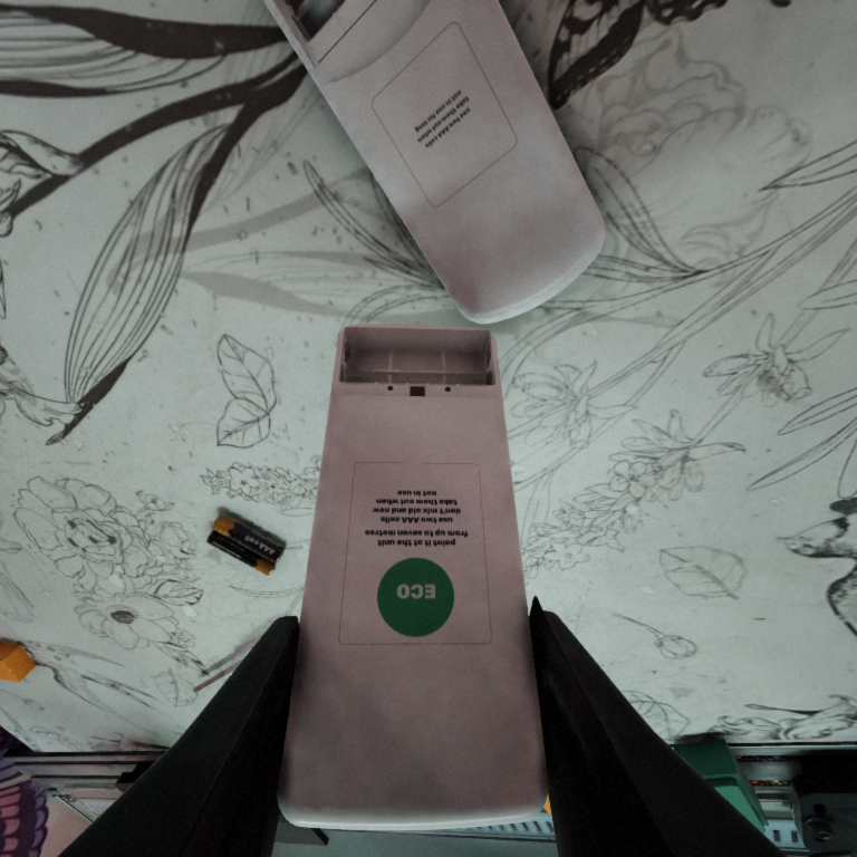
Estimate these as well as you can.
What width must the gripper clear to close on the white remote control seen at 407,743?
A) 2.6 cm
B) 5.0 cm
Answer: B
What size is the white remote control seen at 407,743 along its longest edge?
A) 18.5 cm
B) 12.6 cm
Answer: B
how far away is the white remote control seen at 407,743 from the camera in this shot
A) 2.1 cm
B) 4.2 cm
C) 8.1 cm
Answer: C
